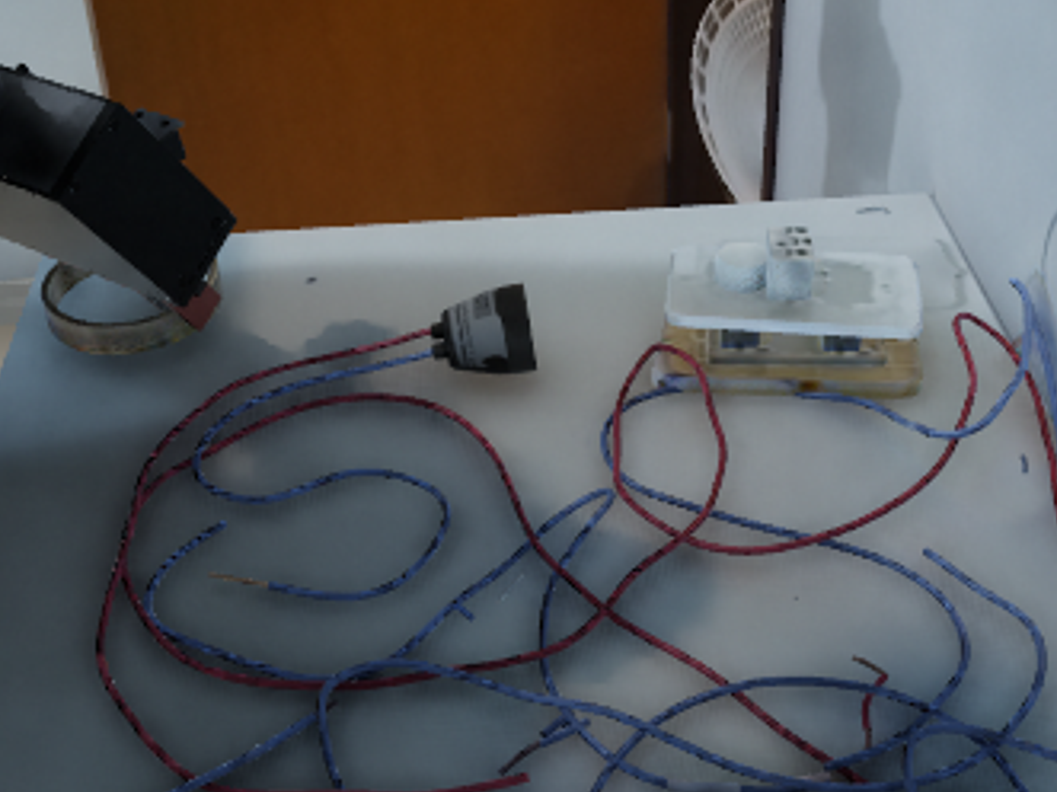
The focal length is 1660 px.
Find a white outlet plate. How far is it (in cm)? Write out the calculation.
Location: (879, 289)
Opposite edges: (670, 273), (919, 287)
Size in the image = √((919 - 670)² + (287 - 273)²) = 249 px
True size ≈ 10.9 cm
Distance = focal length × true size / size in the image = 1660 × 10.9 / 249 = 72.7 cm
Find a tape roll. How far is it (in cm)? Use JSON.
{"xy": [170, 333], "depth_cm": 76.4}
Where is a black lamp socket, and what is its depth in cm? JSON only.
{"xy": [486, 346], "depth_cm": 72.7}
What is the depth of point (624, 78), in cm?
198.0
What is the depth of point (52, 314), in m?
0.77
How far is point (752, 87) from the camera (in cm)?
182.5
